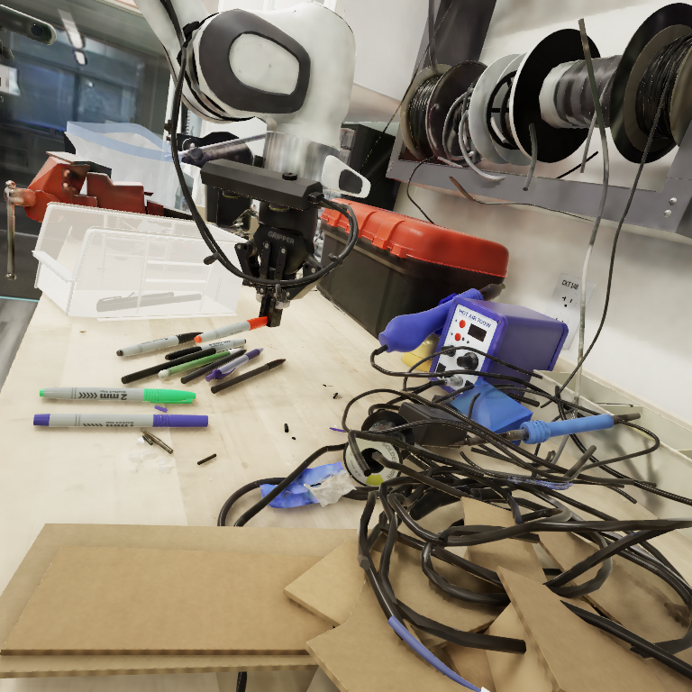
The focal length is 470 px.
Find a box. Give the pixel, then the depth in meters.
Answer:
(166, 275), 0.672 meters

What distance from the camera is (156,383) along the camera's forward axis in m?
0.504

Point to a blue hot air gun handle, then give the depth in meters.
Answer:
[405, 332], 0.684 meters

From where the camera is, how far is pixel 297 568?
0.269 metres

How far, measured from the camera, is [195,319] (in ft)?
2.373

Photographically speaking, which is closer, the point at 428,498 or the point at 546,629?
the point at 546,629

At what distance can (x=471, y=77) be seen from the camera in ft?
2.998

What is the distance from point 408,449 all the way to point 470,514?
7.1cm

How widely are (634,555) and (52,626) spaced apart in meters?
0.355

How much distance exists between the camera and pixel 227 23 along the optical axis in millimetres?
441

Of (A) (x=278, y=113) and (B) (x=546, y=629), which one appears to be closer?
(B) (x=546, y=629)

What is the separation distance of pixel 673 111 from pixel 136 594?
63.4cm

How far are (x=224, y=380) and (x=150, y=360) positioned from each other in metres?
0.091

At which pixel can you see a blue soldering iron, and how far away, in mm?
(552, 430), 525 mm

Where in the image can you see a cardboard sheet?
[67,622]

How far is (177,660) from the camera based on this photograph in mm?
201

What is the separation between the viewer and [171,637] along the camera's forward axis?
0.208 m

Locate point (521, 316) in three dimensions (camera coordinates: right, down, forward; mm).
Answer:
(240, -40, 642)

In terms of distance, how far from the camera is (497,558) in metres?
0.300

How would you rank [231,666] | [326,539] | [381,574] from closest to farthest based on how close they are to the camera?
[231,666] → [381,574] → [326,539]

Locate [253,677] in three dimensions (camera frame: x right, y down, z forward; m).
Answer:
(-0.047, 0.170, 0.241)

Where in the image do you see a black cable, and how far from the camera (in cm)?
[322,450], 42.7 cm
